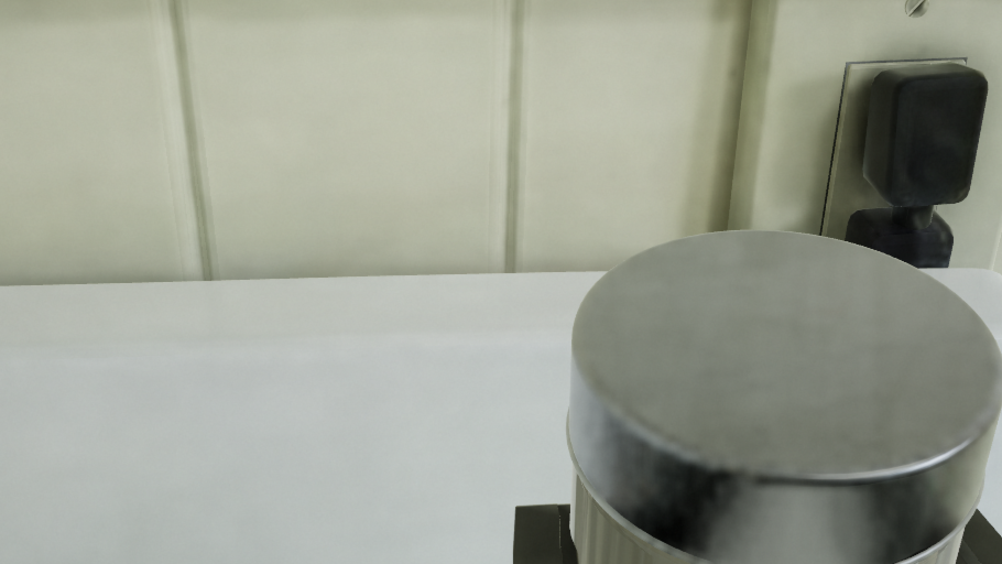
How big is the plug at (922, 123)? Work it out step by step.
Physical size ~ 4.3 cm
Opposite edges: (904, 226), (934, 64)
Apparent size = sqrt((934 - 904)**2 + (226 - 64)**2) = 165 px
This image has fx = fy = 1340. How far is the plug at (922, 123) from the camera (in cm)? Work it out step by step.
Distance = focal length * physical size / apparent size = 1340 * 4.3 / 165 = 34.9 cm
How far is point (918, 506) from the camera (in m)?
0.12
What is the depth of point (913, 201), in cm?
34.4
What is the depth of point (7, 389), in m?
0.32
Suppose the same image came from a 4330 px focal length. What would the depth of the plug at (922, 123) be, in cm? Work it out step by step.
Distance = focal length * physical size / apparent size = 4330 * 4.3 / 165 = 112.8 cm
